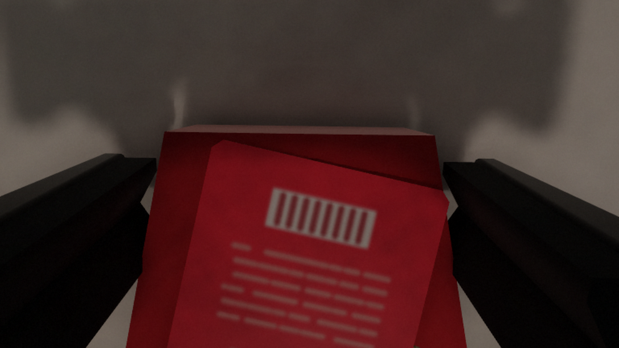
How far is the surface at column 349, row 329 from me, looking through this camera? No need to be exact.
4 inches
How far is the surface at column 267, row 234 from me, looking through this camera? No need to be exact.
3 inches
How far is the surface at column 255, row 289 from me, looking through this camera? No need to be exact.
4 inches
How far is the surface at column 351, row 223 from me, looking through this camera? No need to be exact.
4 inches
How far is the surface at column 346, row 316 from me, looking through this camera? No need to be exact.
4 inches
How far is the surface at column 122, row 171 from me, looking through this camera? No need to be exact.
3 inches
